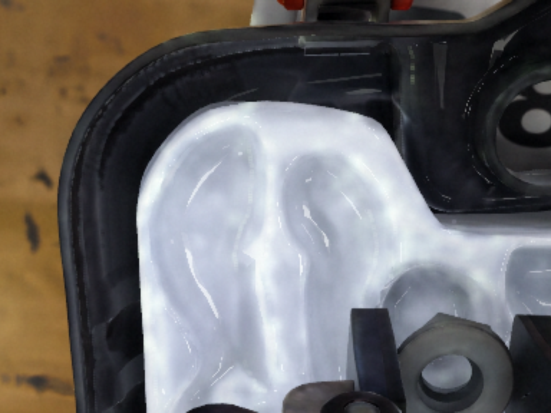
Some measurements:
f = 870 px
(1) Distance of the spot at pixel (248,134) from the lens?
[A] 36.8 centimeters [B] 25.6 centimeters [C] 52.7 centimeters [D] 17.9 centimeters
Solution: D
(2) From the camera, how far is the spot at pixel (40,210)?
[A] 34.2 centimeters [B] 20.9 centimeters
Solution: A
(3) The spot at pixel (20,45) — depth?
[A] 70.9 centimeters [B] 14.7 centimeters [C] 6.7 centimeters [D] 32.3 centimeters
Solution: D
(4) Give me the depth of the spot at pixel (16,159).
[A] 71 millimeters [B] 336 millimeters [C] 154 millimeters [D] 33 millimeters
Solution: B
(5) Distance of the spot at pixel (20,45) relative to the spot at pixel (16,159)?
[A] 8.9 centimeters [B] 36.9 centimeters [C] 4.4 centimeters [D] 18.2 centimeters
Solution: C
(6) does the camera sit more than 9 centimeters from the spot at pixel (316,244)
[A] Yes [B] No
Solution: A
